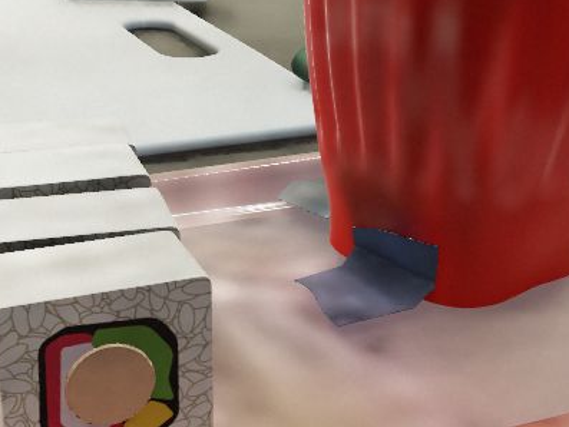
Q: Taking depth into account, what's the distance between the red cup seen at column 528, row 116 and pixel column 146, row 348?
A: A string stretched from the red cup seen at column 528, row 116 to pixel column 146, row 348 would measure 9.4 cm.
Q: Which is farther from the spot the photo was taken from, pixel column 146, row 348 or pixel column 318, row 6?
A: Of pixel column 146, row 348 and pixel column 318, row 6, the more distant from the viewpoint is pixel column 318, row 6.
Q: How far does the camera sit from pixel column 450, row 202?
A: Judging by eye, pixel column 450, row 202 is 22.9 cm from the camera.
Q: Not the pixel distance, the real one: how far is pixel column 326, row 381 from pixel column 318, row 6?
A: Going straight from pixel column 326, row 381 to pixel column 318, row 6 covers 8.2 cm.
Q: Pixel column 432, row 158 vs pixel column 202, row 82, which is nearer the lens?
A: Of pixel column 202, row 82 and pixel column 432, row 158, the one nearer the lens is pixel column 432, row 158.
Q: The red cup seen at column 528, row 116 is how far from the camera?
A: The distance from the camera to the red cup seen at column 528, row 116 is 21.8 cm.
